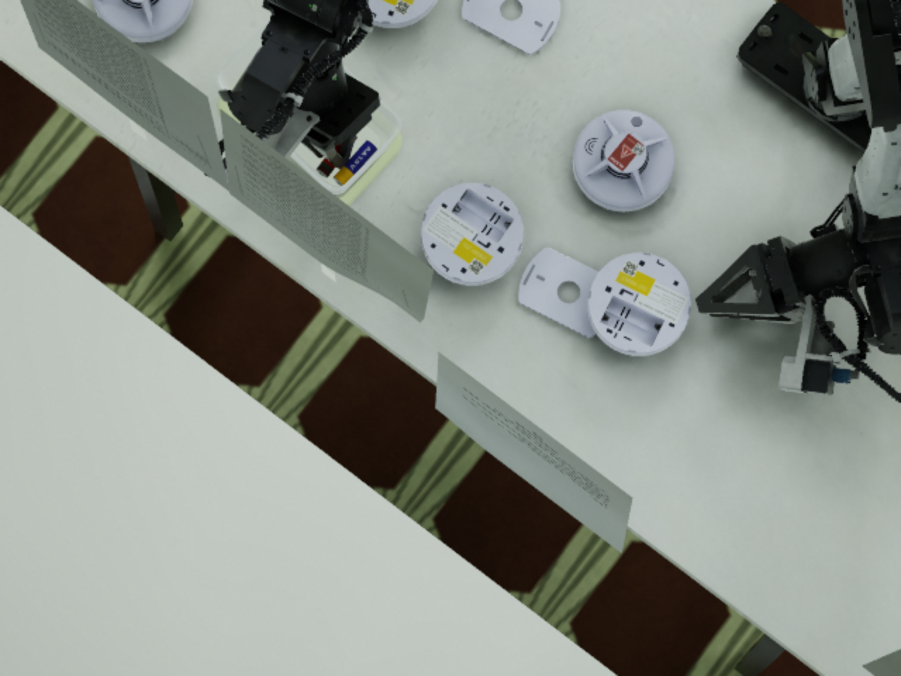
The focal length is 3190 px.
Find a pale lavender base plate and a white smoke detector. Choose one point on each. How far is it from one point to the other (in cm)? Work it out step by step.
Pale lavender base plate: at (537, 293), depth ≈ 302.6 cm
White smoke detector: at (648, 310), depth ≈ 298.8 cm
Gap across the image ≈ 10.4 cm
Depth gap = 302.6 - 298.8 = 3.8 cm
Straight-line distance = sqrt(gap across the image^2 + depth gap^2) = sqrt(10.4^2 + 3.8^2) = 11.1 cm
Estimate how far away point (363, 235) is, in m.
2.443
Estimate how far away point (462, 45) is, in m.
3.079
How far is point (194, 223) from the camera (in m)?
3.807
